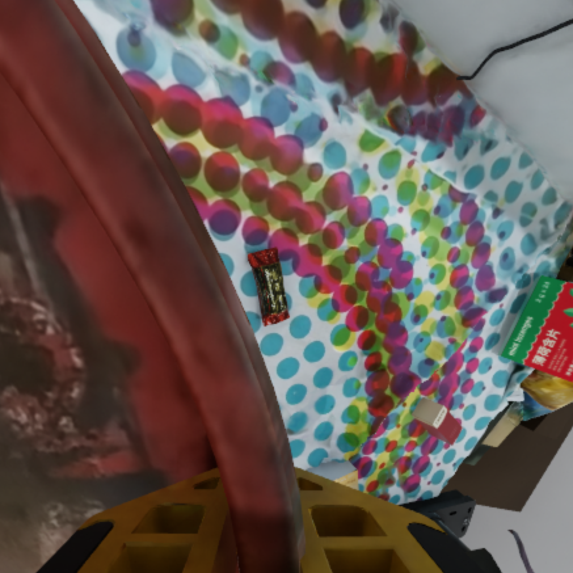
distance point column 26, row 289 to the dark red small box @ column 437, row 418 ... 0.446m
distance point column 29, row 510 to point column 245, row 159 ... 0.267m
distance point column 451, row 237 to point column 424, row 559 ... 0.403m
